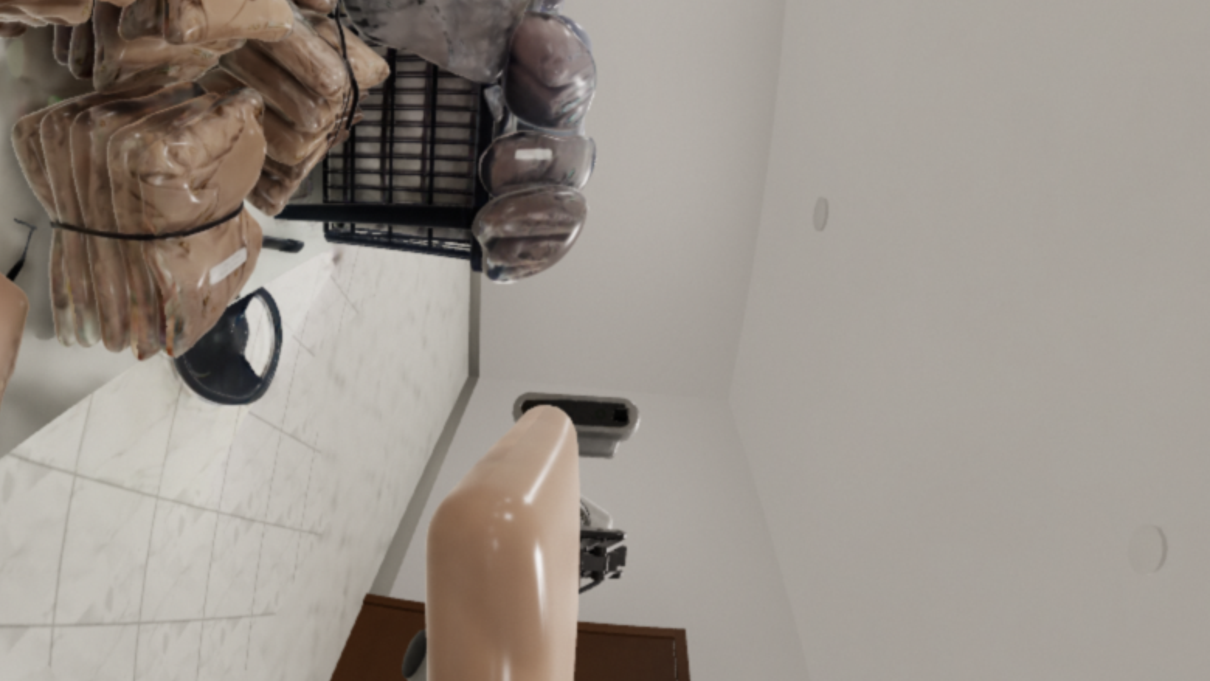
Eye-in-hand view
(1) Do you know how wide the brownish-grey packet at (532,224) is? Report lengths in millimetres. Return JSON.
Solution: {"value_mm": 129}
(2) Using depth, how far is the brownish-grey packet at (532,224) from the clear plastic bag at (438,5)? Report lengths in millimetres. Return JSON.
Solution: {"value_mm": 273}
(3) Camera-to-brownish-grey packet at (532,224) range? Report lengths in millimetres. Return JSON.
Solution: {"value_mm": 708}
